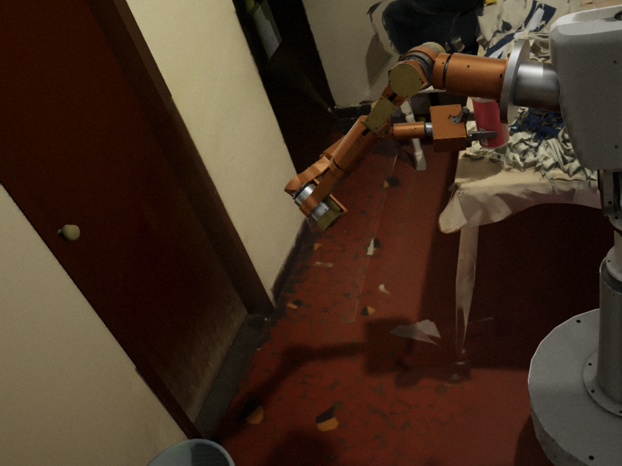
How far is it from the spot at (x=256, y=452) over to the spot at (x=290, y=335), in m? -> 0.51
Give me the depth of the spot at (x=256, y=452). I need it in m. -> 2.38
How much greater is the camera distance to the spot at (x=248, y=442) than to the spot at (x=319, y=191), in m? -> 0.82
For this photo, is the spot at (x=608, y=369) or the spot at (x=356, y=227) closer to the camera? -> spot at (x=608, y=369)
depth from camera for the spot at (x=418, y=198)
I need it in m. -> 3.14
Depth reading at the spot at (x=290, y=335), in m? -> 2.74
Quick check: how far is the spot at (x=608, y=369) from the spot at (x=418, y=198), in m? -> 1.53
